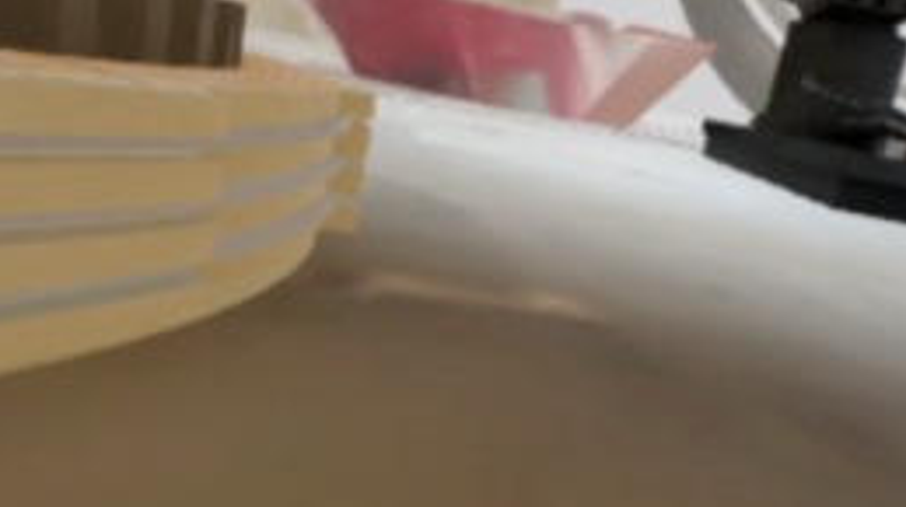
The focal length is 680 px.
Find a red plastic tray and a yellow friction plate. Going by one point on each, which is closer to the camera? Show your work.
Red plastic tray: pixel (477, 50), depth ≈ 47.5 cm
Yellow friction plate: pixel (190, 176), depth ≈ 4.7 cm
Comparison: 4.7 < 47.5
Closer: yellow friction plate
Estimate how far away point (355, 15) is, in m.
0.475
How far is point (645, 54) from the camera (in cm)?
53.3
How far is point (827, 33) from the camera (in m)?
0.335
